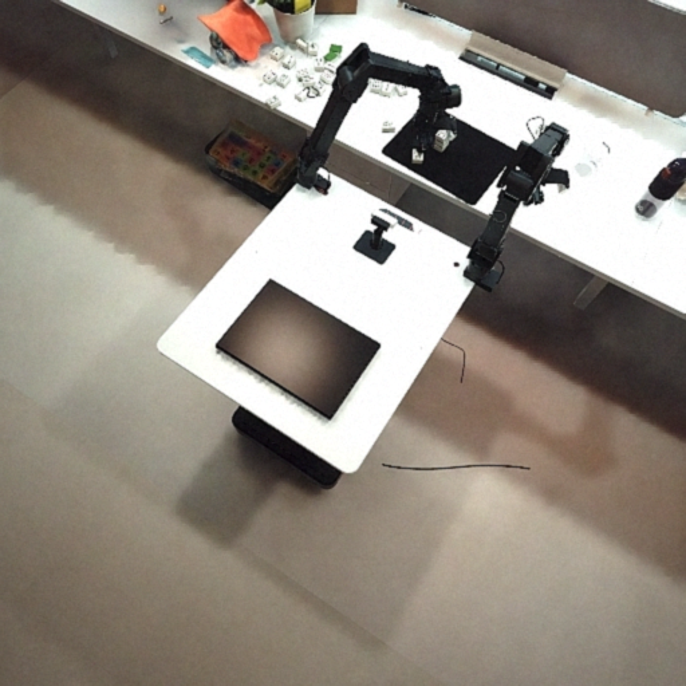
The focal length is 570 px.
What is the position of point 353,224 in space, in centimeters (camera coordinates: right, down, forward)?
(3.1, -36.9, 176.3)

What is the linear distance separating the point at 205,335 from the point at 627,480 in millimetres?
1718

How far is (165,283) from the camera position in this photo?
251.7 centimetres

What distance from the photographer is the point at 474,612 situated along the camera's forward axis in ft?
6.602

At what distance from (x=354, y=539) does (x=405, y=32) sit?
189.8cm

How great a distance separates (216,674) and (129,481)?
29.53 inches

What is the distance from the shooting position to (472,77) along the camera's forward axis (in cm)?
203.6

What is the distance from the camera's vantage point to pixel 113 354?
2.375 metres

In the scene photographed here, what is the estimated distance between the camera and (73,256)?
2561 millimetres

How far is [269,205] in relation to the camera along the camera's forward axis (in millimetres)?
2652

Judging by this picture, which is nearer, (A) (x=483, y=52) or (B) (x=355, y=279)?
(B) (x=355, y=279)

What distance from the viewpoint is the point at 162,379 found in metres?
2.335

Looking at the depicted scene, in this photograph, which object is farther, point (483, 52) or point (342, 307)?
point (483, 52)

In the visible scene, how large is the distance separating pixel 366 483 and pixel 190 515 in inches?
26.42

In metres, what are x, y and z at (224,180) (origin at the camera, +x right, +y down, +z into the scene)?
(-0.574, -0.788, 2.745)

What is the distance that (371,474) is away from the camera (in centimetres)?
219.9

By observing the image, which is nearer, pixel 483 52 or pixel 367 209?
pixel 367 209
